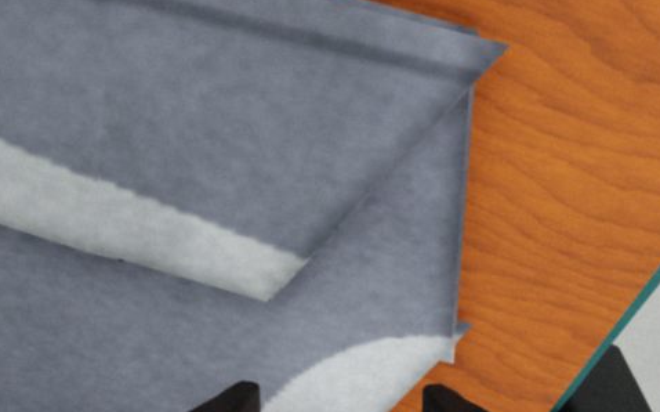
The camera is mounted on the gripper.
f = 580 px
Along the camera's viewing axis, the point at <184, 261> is 11.3 centimeters out.
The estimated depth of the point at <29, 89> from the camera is 9.6 centimeters.
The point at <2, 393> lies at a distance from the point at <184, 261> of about 6.9 centimeters.
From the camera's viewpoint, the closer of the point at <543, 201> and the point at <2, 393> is the point at <543, 201>.
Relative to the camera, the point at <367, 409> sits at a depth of 13.9 centimeters.
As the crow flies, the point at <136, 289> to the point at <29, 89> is 4.6 centimeters.
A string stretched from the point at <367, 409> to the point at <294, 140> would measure 7.5 centimeters.
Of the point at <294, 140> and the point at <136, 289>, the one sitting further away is the point at <136, 289>.
